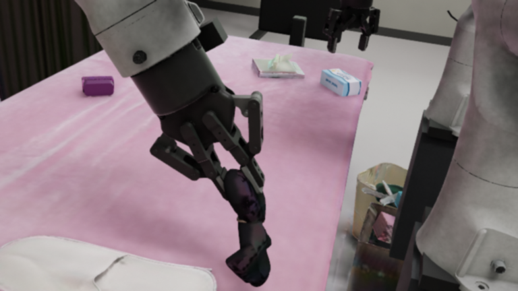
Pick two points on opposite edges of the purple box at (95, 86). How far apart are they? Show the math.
True size ≈ 6.5 cm
Edges: (82, 86), (113, 86)
Size in the image = 113 - 82 = 31 px
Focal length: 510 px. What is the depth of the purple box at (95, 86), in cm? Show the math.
Depth = focal length * true size / size in the image = 510 * 6.5 / 31 = 106.9 cm
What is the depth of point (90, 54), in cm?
193.4
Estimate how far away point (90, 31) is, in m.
1.898
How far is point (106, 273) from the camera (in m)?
0.620
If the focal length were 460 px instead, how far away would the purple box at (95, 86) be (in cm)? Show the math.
Depth = focal length * true size / size in the image = 460 * 6.5 / 31 = 96.5 cm
